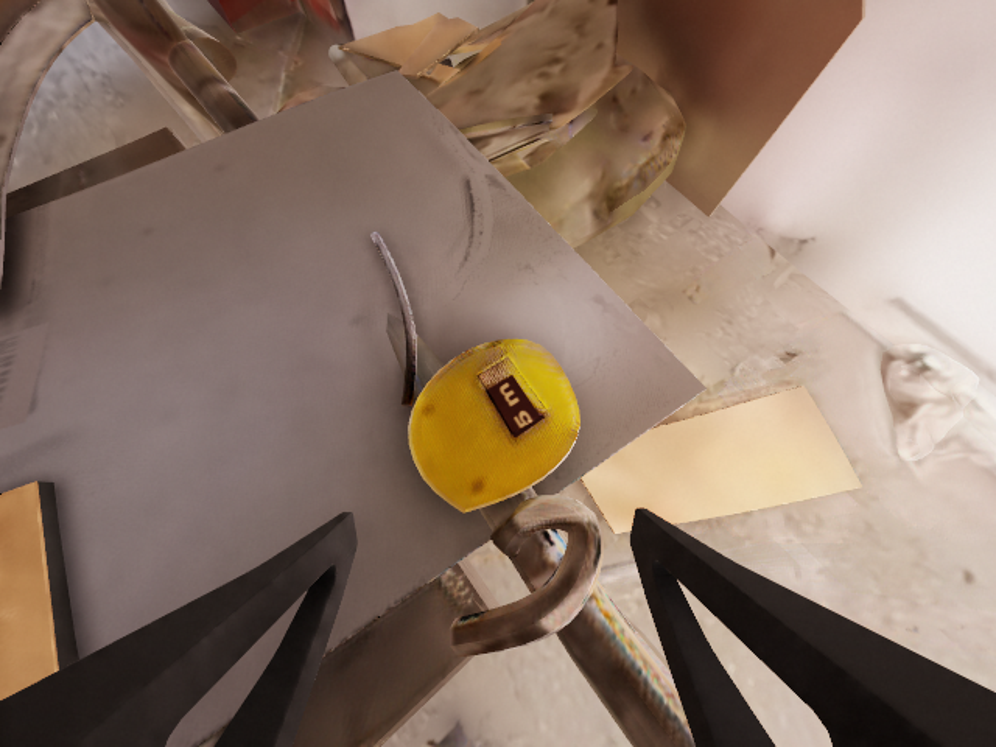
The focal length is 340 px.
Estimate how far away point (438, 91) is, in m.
0.516
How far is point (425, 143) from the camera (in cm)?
24.1
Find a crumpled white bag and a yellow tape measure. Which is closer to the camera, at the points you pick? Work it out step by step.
Crumpled white bag: at (929, 380), depth ≈ 67.9 cm
Yellow tape measure: at (514, 433), depth ≈ 15.0 cm
Depths: 15.0 < 67.9
Closer: yellow tape measure
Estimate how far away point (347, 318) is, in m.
0.199
